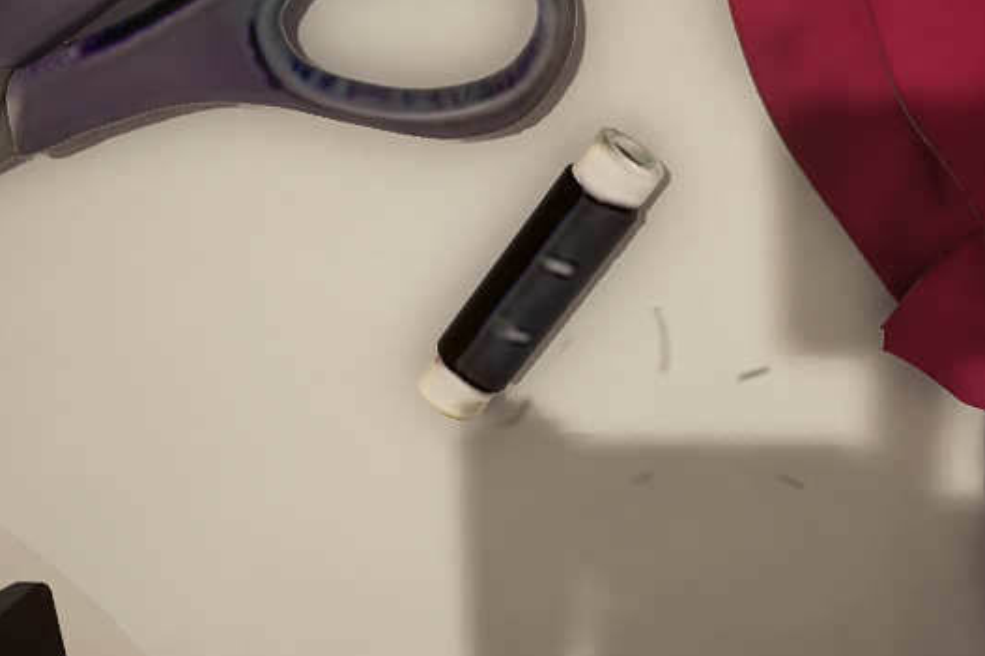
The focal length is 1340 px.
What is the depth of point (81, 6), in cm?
21.5
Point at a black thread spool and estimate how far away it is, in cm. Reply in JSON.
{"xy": [471, 372], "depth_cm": 24.3}
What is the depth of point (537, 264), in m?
0.23
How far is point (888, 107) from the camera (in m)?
0.23
